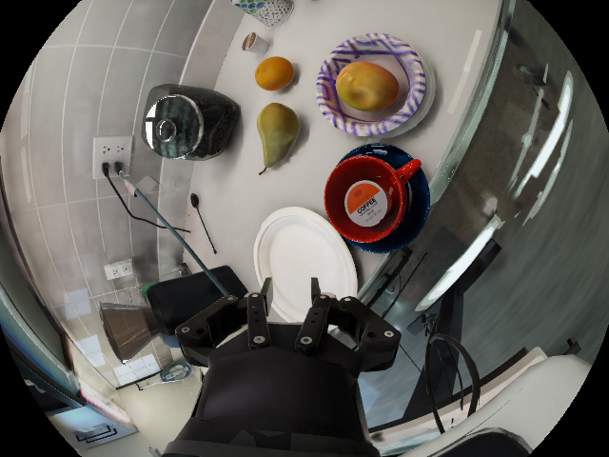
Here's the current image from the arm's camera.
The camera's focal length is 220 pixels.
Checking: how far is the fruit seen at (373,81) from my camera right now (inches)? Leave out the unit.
7.4
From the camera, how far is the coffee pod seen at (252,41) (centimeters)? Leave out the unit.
31.5
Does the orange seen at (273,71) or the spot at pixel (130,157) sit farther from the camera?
spot at pixel (130,157)
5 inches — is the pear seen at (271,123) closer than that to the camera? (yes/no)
No.
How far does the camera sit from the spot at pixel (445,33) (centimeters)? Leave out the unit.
16.2
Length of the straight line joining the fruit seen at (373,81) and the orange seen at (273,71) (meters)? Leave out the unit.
0.189
